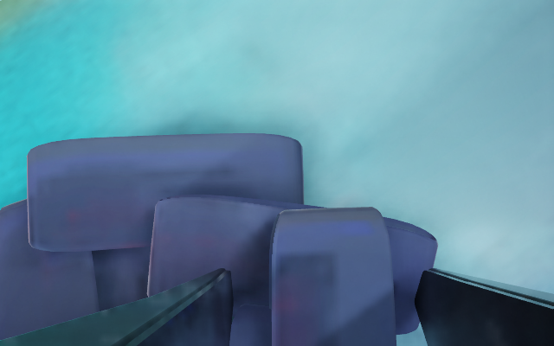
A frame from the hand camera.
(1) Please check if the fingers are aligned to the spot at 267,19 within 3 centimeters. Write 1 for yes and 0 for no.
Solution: 0
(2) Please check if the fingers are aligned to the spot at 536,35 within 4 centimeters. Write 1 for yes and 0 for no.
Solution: 0
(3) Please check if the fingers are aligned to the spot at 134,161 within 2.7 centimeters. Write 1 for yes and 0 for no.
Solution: 0
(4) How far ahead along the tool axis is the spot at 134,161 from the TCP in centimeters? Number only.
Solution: 2
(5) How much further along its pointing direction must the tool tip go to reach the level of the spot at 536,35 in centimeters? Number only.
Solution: 5
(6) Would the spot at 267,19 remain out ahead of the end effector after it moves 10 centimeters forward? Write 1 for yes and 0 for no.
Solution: 0
